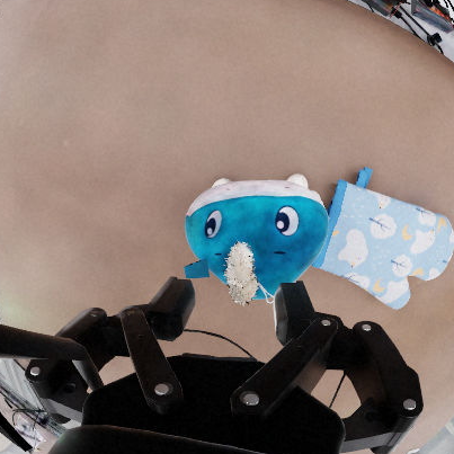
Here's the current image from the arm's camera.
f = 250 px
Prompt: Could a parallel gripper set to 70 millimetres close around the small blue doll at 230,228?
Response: No

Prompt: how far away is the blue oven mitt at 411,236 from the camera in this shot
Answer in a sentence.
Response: I'd say 333 millimetres.

